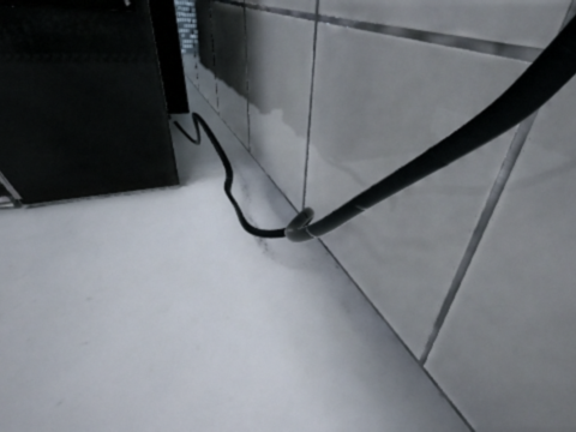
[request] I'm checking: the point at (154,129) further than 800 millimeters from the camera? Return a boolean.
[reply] False
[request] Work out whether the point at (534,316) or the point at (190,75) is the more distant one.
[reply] The point at (190,75)
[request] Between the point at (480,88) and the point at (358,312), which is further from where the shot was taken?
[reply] The point at (358,312)
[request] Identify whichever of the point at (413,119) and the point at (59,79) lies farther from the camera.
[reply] The point at (59,79)
